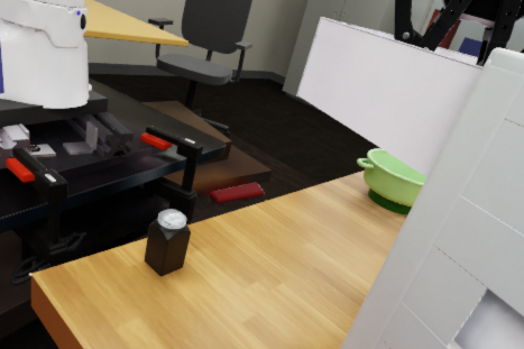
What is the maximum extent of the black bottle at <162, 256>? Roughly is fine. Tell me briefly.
Estimated 0.08 metres.

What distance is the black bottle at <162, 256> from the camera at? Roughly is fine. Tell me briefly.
Approximately 0.43 metres.

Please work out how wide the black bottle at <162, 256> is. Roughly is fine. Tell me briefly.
Around 0.04 metres, I'd say.

